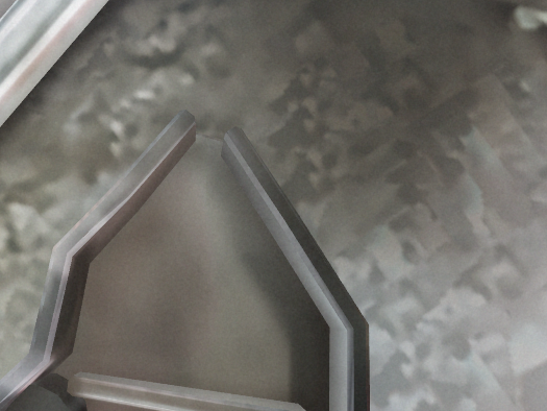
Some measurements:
From the lens, the spot at (96, 214) is about 7.6 cm away.
In camera coordinates, the spot at (270, 200) has a depth of 8.0 cm.
The range from the camera to the spot at (226, 354) is 8.1 cm.
The picture puts the spot at (167, 395) at a depth of 7.3 cm.
The picture puts the spot at (137, 259) at a depth of 8.6 cm.
The spot at (70, 232) has a depth from the camera of 7.4 cm.
The vector from the spot at (226, 354) to the spot at (137, 259) has a length of 2.4 cm.
